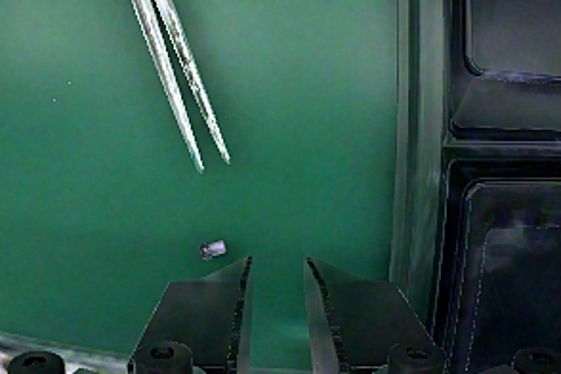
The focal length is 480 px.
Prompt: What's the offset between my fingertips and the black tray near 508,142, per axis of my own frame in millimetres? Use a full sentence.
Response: To touch the black tray near 508,142, the robot must shift its gripper 63 mm to the right, 29 mm up and 10 mm forward.

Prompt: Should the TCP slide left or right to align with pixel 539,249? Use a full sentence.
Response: In the photo, pixel 539,249 is found to the right of the gripper.

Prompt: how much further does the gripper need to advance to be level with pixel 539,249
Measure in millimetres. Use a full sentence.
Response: For the fingertips to be even with pixel 539,249, the arm must advance 14 mm.

